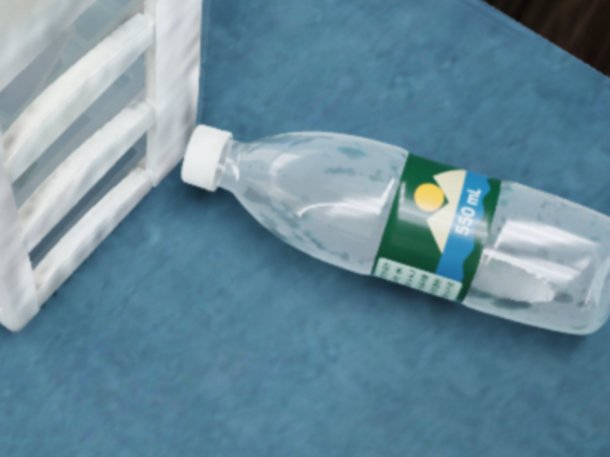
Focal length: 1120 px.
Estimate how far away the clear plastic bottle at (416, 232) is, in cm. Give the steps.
Real span ≈ 6.3 cm
Edge pixels: (401, 283), (439, 161)
Apparent span = √((439 - 401)² + (283 - 161)²) = 128 px
Depth = focal length × real span / apparent span = 1120 × 6.3 / 128 = 55.1 cm
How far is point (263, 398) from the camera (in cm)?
56.0
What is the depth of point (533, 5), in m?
1.06
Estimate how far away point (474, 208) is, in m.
0.54
